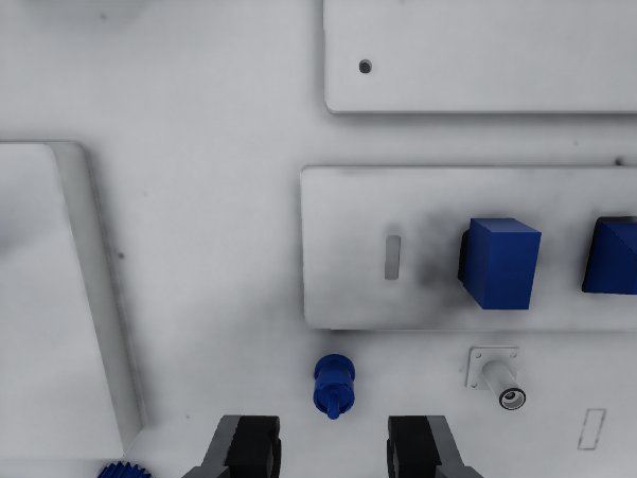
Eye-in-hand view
Q: Is the separation between the blue tapered block seen at 622,247 and the tool tip below 5 cm? Yes or no?
A: No.
Q: Tell me the horizontal and vertical moves to align the end effector with the surface at 590,437.
A: Right by 9.9 cm, down by 3.3 cm.
Q: alignment move for the surface at 305,219?
A: Left by 0.8 cm, up by 5.4 cm.
